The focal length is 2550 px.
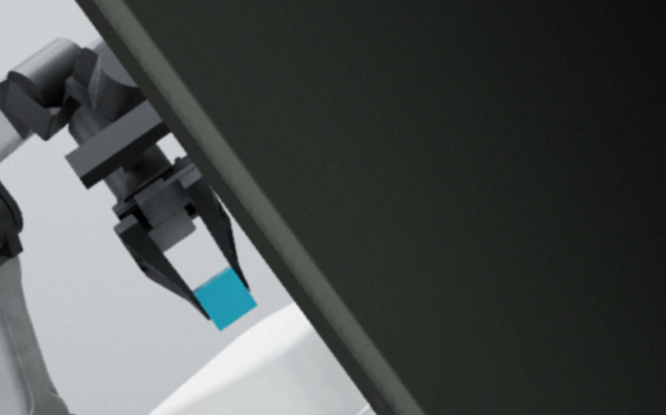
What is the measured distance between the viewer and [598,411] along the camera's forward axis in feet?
3.211

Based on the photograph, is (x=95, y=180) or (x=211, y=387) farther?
(x=211, y=387)

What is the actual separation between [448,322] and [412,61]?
113mm

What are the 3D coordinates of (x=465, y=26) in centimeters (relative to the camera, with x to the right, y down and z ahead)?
(5.3, -7.3, 102.7)

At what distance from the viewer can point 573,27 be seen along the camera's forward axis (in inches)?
42.39

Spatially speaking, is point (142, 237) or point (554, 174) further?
point (142, 237)

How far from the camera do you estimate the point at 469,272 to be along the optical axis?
0.963 metres

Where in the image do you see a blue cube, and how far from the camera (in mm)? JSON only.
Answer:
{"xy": [220, 300], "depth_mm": 2190}

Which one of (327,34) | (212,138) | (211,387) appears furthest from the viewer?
(211,387)

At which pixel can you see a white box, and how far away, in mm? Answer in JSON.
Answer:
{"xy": [224, 410], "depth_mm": 2288}

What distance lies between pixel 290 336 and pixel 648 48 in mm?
1147

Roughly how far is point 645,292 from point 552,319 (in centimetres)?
6.3

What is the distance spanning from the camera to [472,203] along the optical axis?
98.1 cm

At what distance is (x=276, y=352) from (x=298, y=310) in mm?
156

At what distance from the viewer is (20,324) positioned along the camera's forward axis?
2480 millimetres

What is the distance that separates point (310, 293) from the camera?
0.915 m

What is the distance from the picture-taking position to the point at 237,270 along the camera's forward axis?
7.203ft

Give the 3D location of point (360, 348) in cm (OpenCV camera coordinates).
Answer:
(1.0, 5.1, 91.5)

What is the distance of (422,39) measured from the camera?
1004mm
